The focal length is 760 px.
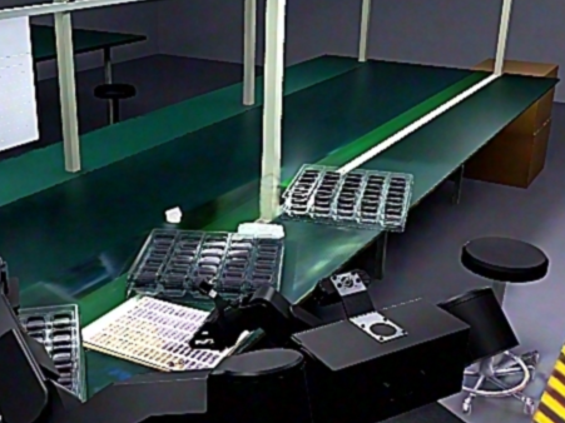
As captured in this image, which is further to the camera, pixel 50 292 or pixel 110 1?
pixel 110 1

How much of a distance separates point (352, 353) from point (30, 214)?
5.131 ft

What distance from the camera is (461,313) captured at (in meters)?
1.253

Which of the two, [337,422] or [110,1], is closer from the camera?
[337,422]

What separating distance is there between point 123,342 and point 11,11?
4.095 feet

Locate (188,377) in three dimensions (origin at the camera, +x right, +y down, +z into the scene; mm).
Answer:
(-137, 242, 1099)

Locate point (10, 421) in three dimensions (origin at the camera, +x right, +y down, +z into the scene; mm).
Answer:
(-407, 315, 1108)

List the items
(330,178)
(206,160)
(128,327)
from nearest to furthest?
(128,327), (330,178), (206,160)

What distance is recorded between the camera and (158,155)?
2992 mm

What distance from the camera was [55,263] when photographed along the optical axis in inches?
80.47

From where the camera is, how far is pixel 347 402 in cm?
110.0

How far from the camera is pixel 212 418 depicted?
107.6 centimetres

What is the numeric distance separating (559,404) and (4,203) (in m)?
2.186

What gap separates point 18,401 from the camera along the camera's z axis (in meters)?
1.121

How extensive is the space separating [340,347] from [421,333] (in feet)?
0.441

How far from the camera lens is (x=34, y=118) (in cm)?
251.9

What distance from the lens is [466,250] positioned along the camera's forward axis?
2860mm

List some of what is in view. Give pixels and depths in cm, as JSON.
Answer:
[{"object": "empty clear tray", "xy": [167, 269], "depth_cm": 190.5}, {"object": "white slotted parts board", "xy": [147, 344], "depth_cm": 165.9}]
